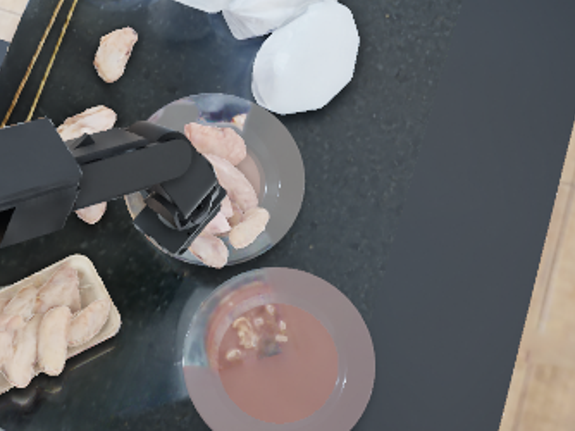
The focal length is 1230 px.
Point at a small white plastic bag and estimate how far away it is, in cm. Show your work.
Location: (293, 78)
Opposite edges: (261, 105), (352, 13)
Apparent size = sqrt((352 - 261)**2 + (105 - 13)**2) = 129 px
Actual size ~ 18.1 cm
Depth = focal length * actual size / apparent size = 1230 * 18.1 / 129 = 172.6 cm
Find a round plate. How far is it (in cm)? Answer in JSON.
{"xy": [262, 133], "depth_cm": 160.8}
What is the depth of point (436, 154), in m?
1.620
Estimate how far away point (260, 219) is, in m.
1.560
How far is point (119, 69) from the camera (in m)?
1.660
